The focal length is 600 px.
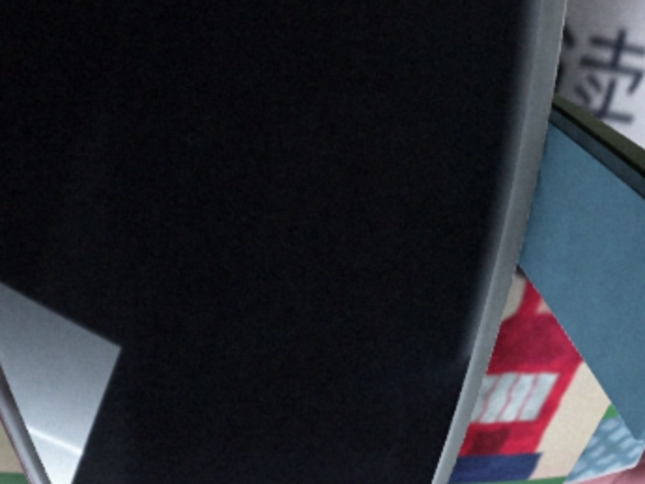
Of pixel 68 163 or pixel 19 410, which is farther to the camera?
pixel 19 410

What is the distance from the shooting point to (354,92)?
0.067 m

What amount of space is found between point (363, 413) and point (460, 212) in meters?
0.040

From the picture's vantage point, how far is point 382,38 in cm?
6.4

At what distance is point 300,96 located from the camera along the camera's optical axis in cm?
6.7

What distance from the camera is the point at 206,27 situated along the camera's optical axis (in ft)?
0.199

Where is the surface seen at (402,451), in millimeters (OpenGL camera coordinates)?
(15, -39, -108)

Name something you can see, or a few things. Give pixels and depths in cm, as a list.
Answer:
- black phone [242, 369]: 8.9 cm

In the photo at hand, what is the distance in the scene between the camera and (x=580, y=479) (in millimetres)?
174

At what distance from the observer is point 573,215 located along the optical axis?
0.070m

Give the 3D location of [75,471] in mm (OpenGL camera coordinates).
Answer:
(-44, -44, -100)

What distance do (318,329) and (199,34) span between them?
45mm

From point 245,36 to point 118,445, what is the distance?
7.3 centimetres

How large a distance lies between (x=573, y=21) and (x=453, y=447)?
0.257 feet

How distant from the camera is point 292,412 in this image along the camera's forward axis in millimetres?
97

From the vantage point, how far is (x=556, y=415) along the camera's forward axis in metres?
0.138

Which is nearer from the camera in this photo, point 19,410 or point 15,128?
point 15,128
